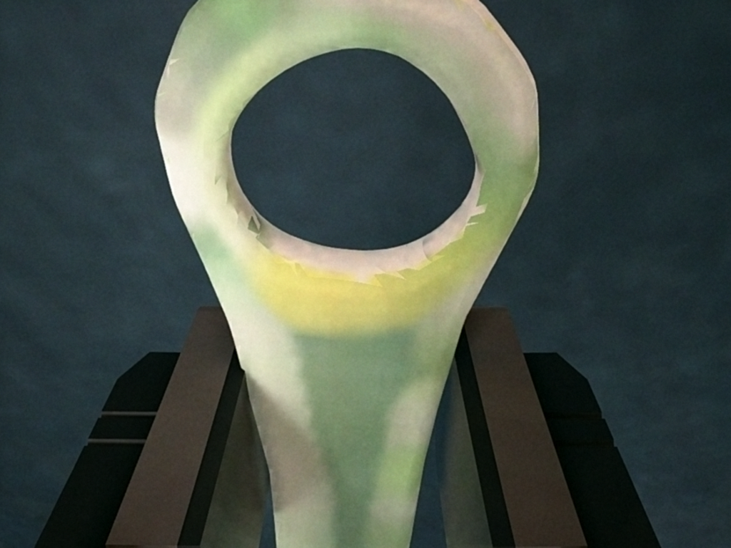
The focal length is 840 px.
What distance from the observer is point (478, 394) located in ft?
0.244

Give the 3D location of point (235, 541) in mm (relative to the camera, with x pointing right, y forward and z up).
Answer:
(-11, 73, -23)

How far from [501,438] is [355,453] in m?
0.020

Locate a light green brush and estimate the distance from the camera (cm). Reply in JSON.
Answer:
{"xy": [321, 404], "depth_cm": 7.9}

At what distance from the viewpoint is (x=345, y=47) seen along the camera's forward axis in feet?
0.193

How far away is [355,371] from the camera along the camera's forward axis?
0.252ft

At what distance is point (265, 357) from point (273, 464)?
0.048 feet

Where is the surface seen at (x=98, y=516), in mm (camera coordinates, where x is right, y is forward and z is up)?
(-21, 66, -19)

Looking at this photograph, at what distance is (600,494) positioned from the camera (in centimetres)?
6.9

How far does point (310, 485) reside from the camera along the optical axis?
0.284 feet

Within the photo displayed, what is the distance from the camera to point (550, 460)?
0.066 meters

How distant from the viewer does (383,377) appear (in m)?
0.077

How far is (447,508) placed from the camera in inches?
3.40

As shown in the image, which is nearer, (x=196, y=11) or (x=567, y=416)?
(x=196, y=11)

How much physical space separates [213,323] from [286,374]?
0.012 meters
